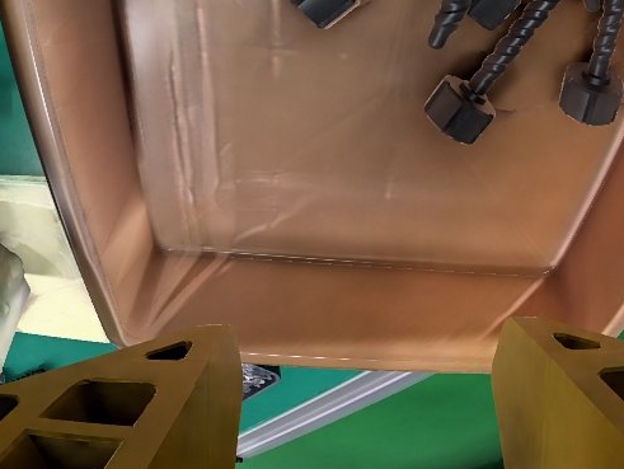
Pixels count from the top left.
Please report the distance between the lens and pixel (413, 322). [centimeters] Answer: 27.9cm.
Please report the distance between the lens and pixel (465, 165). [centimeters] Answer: 24.9cm.
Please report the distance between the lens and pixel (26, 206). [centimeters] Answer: 27.4cm.
